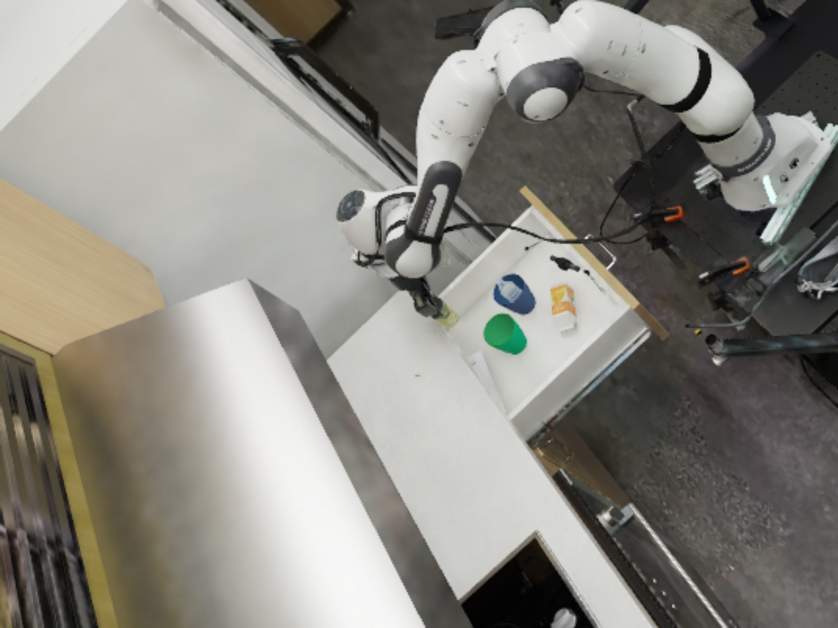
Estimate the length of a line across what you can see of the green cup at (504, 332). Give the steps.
Actual span ≈ 9.8 cm
Edges: (486, 323), (526, 343)
Span in pixels = √((526 − 486)² + (343 − 323)²) = 45 px
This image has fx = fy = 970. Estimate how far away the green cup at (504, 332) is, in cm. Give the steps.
Distance = focal length × actual span / span in pixels = 970 × 9.8 / 45 = 211.2 cm
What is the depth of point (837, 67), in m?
1.979
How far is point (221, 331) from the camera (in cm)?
128.4
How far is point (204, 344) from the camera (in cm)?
126.8
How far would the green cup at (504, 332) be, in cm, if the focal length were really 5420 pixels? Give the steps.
Distance = focal length × actual span / span in pixels = 5420 × 9.8 / 45 = 1180.4 cm
